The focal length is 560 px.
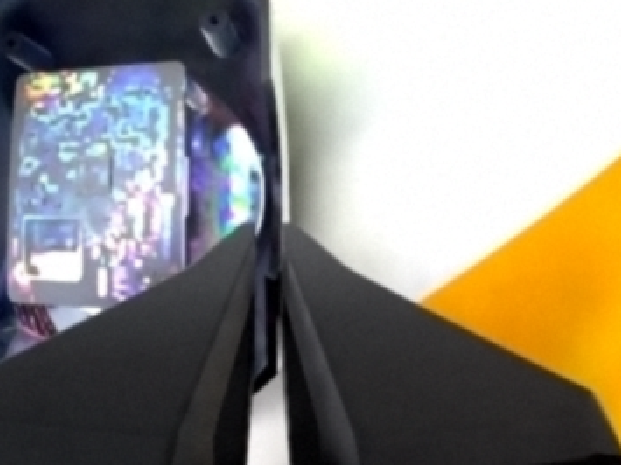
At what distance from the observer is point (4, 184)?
0.13m

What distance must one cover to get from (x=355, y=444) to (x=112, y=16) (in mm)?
124

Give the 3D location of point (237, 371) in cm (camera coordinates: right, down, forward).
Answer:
(-1.2, 2.3, 9.1)

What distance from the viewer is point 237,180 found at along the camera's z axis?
0.13 metres

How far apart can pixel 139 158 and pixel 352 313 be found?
0.07 m

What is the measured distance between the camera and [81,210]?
0.360 feet

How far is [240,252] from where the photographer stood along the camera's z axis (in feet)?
0.26

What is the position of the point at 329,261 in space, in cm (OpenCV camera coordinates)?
(0.3, 0.4, 7.6)

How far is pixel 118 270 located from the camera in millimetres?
109

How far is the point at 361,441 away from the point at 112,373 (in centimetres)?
2.0

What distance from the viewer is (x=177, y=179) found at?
10.9 centimetres

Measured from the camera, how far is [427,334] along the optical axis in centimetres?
5.0

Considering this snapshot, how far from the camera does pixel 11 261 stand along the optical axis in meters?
0.11

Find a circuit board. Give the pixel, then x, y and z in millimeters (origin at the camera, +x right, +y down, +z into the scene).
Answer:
(70, 219), at (-49, -2, 108)
